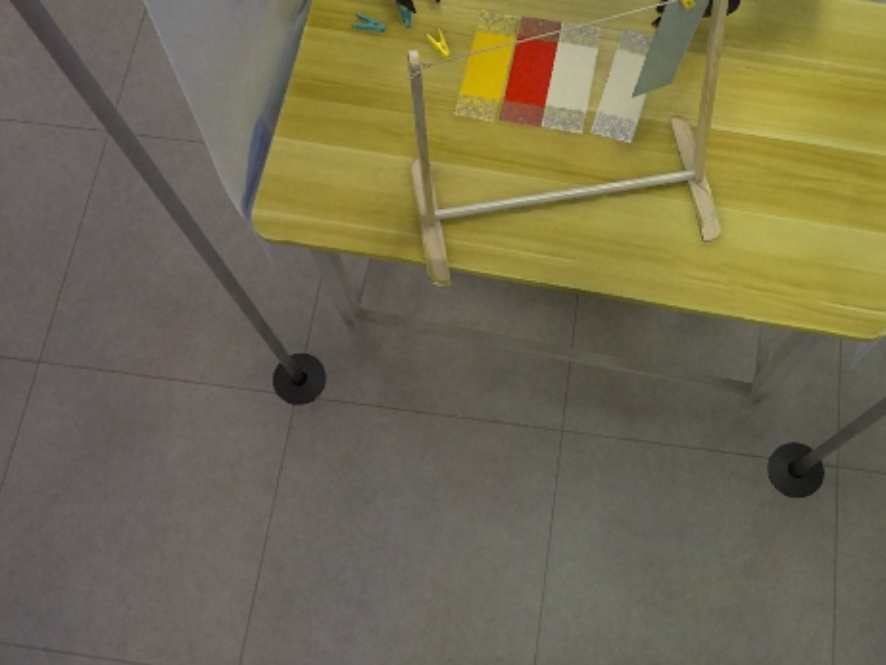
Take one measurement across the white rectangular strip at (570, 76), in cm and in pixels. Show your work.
True size ~ 6.8 cm
Endpoints: (551, 73), (591, 81)
Size in pixels = sqrt((591 - 551)**2 + (81 - 73)**2) = 41 px
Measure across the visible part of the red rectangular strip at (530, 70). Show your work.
True size ~ 6.9 cm
Endpoints: (511, 66), (551, 75)
Size in pixels = sqrt((551 - 511)**2 + (75 - 66)**2) = 41 px
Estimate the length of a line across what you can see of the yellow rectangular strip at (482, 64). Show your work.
True size ~ 6.9 cm
Endpoints: (467, 60), (506, 71)
Size in pixels = sqrt((506 - 467)**2 + (71 - 60)**2) = 41 px
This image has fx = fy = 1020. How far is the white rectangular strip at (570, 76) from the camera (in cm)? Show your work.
Distance from the camera = focal length * true size / size in pixels = 1020 * 6.8 / 41 = 169.2 cm
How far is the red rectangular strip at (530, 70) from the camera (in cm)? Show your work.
Distance from the camera = focal length * true size / size in pixels = 1020 * 6.9 / 41 = 171.7 cm
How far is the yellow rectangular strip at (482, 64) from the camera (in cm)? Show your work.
Distance from the camera = focal length * true size / size in pixels = 1020 * 6.9 / 41 = 171.7 cm
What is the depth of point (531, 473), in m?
2.219
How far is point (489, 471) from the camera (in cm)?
222.3
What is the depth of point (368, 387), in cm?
229.4
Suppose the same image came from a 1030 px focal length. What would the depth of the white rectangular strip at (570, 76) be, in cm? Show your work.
Distance from the camera = focal length * true size / size in pixels = 1030 * 6.8 / 41 = 170.8 cm
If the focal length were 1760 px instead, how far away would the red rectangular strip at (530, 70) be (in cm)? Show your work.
Distance from the camera = focal length * true size / size in pixels = 1760 * 6.9 / 41 = 296.2 cm
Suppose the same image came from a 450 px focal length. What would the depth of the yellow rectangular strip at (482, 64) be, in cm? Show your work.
Distance from the camera = focal length * true size / size in pixels = 450 * 6.9 / 41 = 75.7 cm
